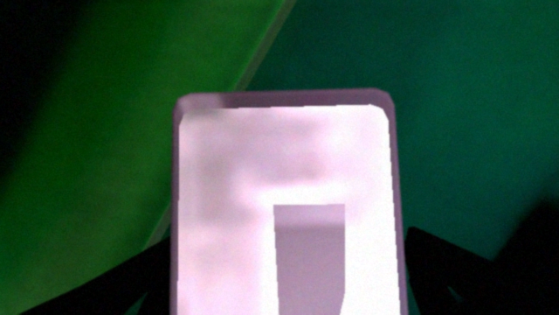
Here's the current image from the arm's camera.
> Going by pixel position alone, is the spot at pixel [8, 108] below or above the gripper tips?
Above
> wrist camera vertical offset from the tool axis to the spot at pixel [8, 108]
Up 23 mm
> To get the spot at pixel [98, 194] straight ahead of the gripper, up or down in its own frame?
Down
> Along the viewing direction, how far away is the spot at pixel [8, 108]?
Approximately 218 mm
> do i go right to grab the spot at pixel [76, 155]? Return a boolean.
False
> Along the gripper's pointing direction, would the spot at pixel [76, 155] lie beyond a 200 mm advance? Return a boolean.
False
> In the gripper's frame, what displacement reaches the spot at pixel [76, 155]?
Left 201 mm, down 18 mm and forward 127 mm
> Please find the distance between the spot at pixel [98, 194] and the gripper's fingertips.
Approximately 223 mm
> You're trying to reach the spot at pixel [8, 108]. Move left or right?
Left
